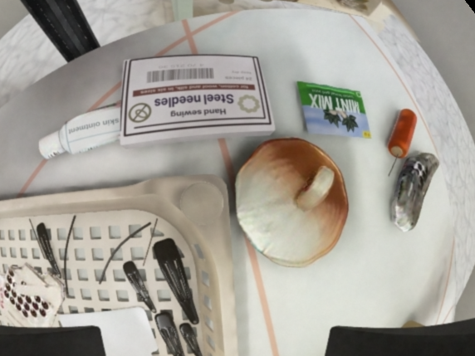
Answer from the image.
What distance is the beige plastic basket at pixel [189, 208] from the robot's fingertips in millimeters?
I'd put it at 58 millimetres.
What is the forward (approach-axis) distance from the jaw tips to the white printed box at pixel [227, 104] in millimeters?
I'd say 67 millimetres.
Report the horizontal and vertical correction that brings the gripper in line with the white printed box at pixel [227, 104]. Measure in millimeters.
Shift it 8 millimetres to the right and 115 millimetres up.
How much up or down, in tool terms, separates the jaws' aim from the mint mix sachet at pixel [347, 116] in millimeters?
Shift 120 millimetres up to line up.
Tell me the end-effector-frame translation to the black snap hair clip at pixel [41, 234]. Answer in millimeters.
The hand-frame displacement from the fingertips to the black snap hair clip at pixel [41, 234] is 123 millimetres to the left, 29 millimetres up and 61 millimetres forward.
